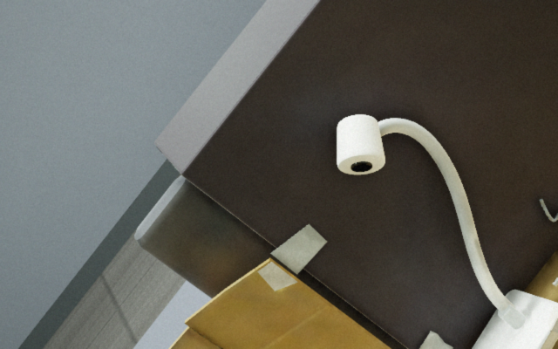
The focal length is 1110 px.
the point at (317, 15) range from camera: 914 millimetres
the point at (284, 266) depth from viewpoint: 1048 millimetres
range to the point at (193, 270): 1021 millimetres
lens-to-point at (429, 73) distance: 953 millimetres
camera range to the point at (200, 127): 948 millimetres
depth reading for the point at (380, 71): 940 millimetres
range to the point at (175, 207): 1004 millimetres
